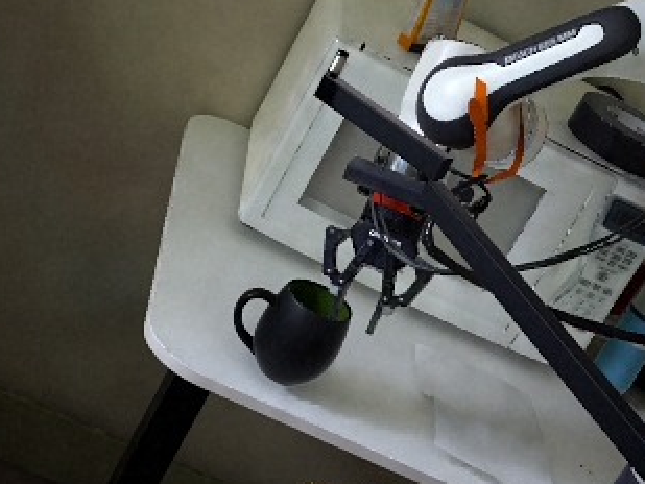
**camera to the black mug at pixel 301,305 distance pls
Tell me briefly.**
Estimated at 2.0 m.

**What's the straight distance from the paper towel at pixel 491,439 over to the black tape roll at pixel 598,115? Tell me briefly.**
Close to 0.5 m.

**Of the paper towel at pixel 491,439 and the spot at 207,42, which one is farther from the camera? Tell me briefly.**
The farther one is the spot at 207,42.

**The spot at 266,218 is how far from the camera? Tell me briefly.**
The spot at 266,218 sits about 2.3 m away.

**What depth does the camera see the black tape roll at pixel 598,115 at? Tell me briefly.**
2.3 m, roughly.

